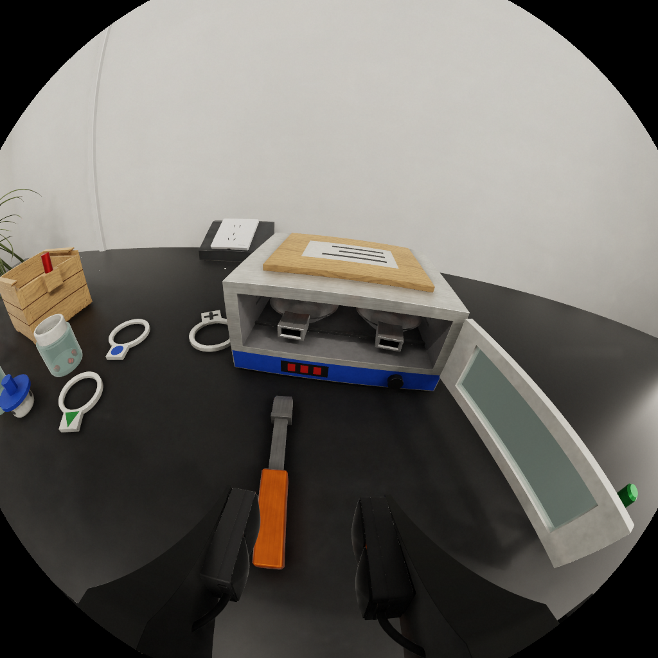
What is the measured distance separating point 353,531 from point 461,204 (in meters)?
0.590

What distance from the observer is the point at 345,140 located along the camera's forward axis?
414 mm

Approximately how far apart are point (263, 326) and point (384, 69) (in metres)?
0.540

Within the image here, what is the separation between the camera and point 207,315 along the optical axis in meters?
0.308

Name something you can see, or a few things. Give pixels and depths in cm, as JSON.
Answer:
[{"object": "dot tag", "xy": [122, 351], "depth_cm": 23.2}, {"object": "triangle tag", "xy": [70, 418], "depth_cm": 14.5}, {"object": "cross tag", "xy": [212, 319], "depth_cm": 30.2}, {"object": "board", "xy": [340, 263], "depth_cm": 22.4}, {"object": "jar", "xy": [52, 337], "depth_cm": 16.4}, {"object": "oven", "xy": [542, 436], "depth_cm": 11.2}]

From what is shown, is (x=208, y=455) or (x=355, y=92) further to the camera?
(x=355, y=92)

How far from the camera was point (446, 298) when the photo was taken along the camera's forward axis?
204mm

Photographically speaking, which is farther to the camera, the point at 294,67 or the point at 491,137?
the point at 491,137

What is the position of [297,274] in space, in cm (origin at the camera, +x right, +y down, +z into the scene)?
(-2.6, -4.6, 21.1)

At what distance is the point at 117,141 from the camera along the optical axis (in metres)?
0.380

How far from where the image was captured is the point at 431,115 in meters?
0.363

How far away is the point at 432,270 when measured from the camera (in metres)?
0.262

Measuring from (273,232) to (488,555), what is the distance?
60.4 centimetres

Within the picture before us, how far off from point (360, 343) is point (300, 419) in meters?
0.093

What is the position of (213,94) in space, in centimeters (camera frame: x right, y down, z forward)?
(-24.6, -50.1, 34.8)

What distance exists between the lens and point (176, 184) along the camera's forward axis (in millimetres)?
467

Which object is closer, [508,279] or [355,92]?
[355,92]

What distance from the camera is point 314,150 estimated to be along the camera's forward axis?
429 millimetres
